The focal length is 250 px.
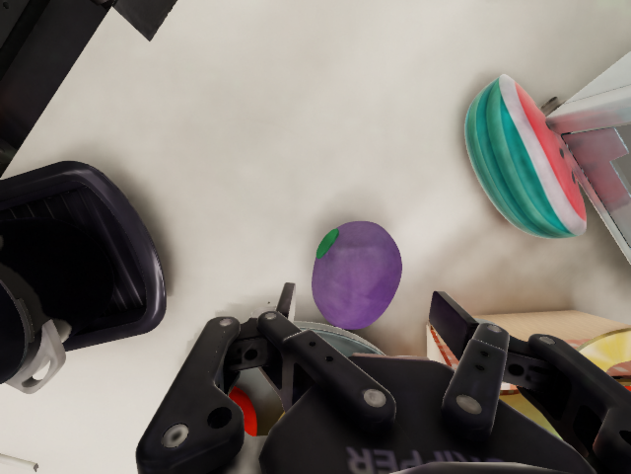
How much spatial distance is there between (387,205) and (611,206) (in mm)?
147

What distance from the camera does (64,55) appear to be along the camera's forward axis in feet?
0.77

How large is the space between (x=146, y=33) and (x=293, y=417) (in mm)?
270

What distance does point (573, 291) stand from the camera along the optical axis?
0.762 ft

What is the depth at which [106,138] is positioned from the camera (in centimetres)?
21.1

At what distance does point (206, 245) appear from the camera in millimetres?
232

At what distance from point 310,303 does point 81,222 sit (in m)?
0.22

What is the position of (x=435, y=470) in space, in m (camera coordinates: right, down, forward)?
(0.018, 0.034, 0.036)

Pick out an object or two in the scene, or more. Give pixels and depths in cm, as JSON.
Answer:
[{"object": "purple rounded toy", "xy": [363, 265], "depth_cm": 16.6}, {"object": "toy watermelon slice", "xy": [529, 165], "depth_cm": 15.9}]

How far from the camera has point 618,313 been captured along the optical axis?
236 mm

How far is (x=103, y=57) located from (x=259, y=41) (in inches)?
4.95

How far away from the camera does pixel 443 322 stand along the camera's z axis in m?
0.14

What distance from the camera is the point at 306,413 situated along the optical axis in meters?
0.07

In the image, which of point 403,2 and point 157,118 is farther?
point 157,118

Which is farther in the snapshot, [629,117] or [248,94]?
[248,94]

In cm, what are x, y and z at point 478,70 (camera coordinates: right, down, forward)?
(12.5, -12.8, 19.1)

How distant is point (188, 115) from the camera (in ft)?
0.67

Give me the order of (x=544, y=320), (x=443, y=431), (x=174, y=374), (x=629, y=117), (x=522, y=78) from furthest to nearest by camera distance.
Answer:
(x=174, y=374) > (x=544, y=320) > (x=522, y=78) > (x=629, y=117) > (x=443, y=431)
